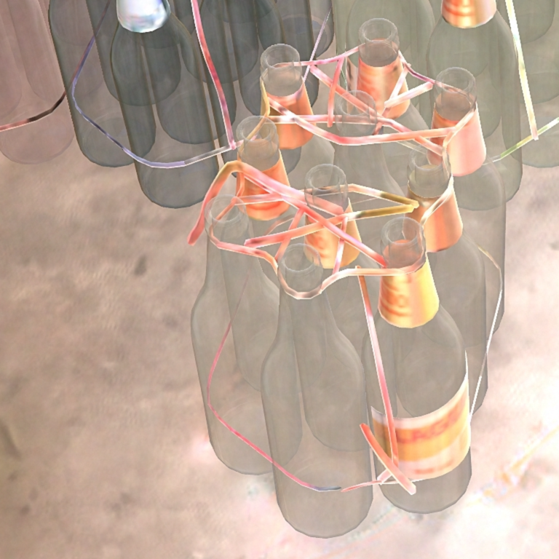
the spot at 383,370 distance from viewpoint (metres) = 1.2
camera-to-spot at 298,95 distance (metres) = 1.2
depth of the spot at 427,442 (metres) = 1.2
